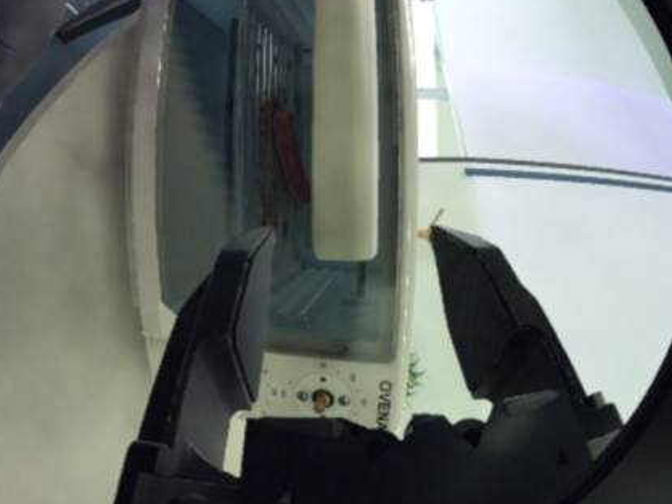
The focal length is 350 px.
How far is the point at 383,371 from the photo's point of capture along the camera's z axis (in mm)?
170

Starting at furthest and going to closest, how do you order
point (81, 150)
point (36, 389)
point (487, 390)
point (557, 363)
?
point (81, 150)
point (36, 389)
point (487, 390)
point (557, 363)

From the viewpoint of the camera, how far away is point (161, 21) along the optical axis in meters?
0.153

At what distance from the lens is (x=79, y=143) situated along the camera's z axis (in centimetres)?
15.4

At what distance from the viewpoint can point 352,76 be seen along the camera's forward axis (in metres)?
0.113

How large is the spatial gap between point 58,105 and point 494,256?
0.209 meters

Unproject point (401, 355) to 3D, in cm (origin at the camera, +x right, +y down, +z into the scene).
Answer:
(3.2, 5.2, 16.7)

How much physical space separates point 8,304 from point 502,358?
0.196 meters

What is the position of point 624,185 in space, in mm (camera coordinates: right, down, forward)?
(1039, -226, 944)

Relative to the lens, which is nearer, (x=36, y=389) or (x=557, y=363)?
(x=557, y=363)

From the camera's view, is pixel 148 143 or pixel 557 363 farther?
pixel 148 143

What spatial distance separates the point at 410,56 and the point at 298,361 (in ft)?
0.533

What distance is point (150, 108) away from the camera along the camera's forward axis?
16.2 centimetres

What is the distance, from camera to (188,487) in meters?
0.033

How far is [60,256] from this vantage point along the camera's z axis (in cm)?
14.8

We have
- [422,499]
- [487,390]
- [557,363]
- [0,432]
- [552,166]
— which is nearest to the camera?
[422,499]

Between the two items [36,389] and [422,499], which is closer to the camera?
[422,499]

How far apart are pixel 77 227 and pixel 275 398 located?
15.0 centimetres

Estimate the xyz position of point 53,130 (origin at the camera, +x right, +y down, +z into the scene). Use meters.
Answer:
(-0.148, -0.063, 0.134)

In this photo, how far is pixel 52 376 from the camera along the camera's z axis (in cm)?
13.8

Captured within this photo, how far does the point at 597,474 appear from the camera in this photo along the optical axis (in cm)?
1.0

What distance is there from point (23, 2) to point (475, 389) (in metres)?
0.437
